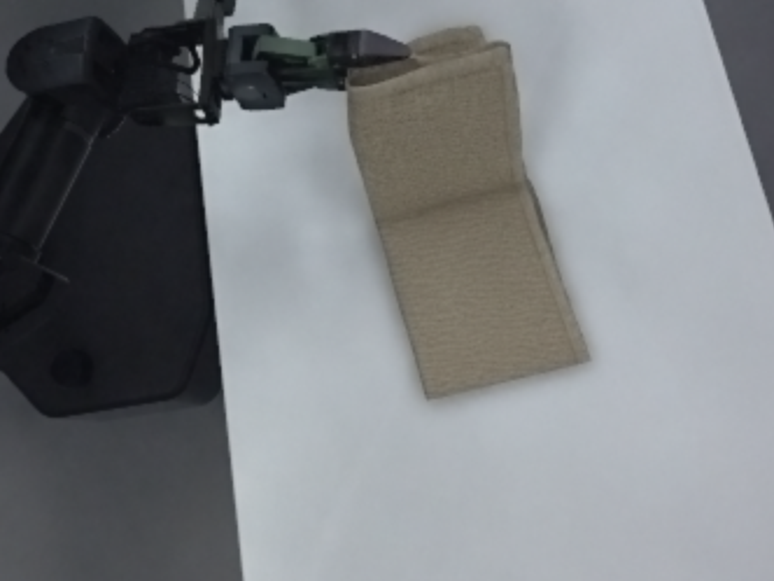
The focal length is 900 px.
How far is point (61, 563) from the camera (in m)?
1.73
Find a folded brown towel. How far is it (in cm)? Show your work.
Position in the image: (432, 162)
Opposite edges: (416, 40), (505, 382)
Size in pixels = √((505 - 416)² + (382 - 40)²) = 353 px
Real size ≈ 39.0 cm
Depth = focal length · real size / size in pixels = 900 · 39.0 / 353 = 99.4 cm
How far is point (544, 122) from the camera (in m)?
1.00
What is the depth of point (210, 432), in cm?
174.8
